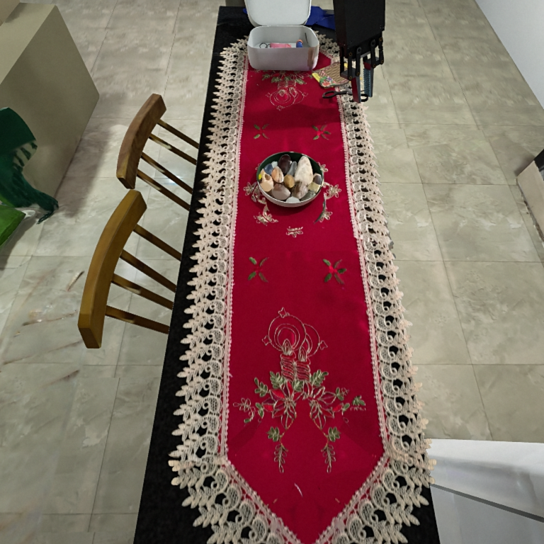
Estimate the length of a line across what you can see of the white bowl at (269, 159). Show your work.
Actual size ~ 14.4 cm
Opposite edges: (256, 179), (323, 179)
Size in the image = 323 - 256 = 67 px
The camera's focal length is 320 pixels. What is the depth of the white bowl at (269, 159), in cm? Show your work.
Depth = focal length * actual size / size in the image = 320 * 14.4 / 67 = 68.8 cm
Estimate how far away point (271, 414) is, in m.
0.49
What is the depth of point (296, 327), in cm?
55.3
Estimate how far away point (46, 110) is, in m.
1.88
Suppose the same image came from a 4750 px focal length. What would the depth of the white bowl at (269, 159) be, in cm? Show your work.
Depth = focal length * actual size / size in the image = 4750 * 14.4 / 67 = 1020.9 cm
